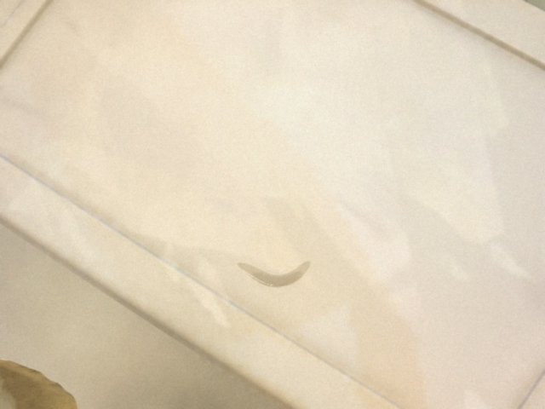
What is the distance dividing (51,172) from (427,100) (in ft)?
0.553

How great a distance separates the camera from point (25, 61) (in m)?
0.779

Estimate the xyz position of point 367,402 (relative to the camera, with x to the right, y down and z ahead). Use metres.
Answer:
(0.038, 0.079, 0.687)

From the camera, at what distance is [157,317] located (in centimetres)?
71.9

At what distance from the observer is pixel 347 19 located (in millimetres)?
758

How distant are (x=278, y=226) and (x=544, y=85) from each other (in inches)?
5.04

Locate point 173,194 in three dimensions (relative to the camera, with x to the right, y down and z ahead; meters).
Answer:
(-0.043, -0.004, 0.741)

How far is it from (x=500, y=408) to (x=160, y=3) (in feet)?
0.800

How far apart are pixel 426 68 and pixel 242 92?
81 millimetres

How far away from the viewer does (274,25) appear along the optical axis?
764 millimetres

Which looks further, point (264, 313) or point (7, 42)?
point (7, 42)

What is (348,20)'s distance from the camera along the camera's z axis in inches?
29.83

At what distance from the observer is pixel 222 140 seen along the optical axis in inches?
29.41

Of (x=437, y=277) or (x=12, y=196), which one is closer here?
(x=437, y=277)

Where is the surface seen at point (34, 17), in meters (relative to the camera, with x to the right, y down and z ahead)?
(-0.109, -0.086, 0.785)

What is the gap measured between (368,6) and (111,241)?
15.4cm

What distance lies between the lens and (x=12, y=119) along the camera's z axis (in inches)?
30.29

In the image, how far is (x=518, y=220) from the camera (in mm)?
708

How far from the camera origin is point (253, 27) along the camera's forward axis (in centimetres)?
76.5

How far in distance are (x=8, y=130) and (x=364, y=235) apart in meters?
0.171

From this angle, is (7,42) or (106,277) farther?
(7,42)
